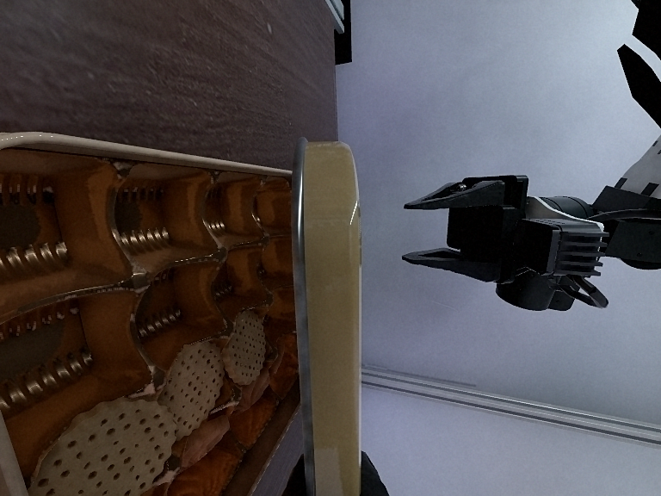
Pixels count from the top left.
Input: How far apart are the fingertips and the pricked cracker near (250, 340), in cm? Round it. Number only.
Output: 11
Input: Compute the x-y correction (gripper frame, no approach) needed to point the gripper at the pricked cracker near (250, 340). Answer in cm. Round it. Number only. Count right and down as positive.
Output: (-5, 2)
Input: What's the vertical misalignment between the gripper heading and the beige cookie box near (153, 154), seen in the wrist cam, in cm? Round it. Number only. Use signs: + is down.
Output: -9
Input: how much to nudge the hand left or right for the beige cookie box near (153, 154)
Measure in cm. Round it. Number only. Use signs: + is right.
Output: -6
